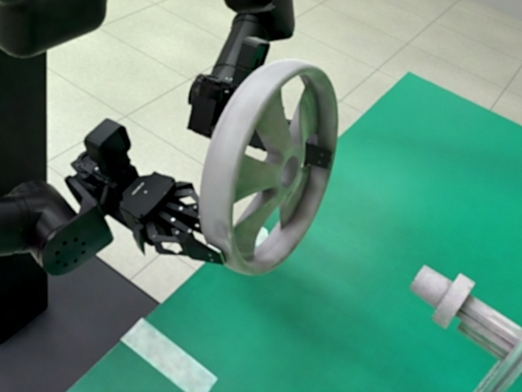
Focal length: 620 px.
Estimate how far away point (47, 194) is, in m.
0.840
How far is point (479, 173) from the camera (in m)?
1.426
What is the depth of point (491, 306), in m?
1.117
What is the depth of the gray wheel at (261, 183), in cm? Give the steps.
Real span ≈ 27.5 cm
Endpoints: (233, 270), (303, 60)
Span in the image = √((303 - 233)² + (270 - 60)²) = 221 px
Distance = focal length × real span / span in the image = 620 × 27.5 / 221 = 77.1 cm
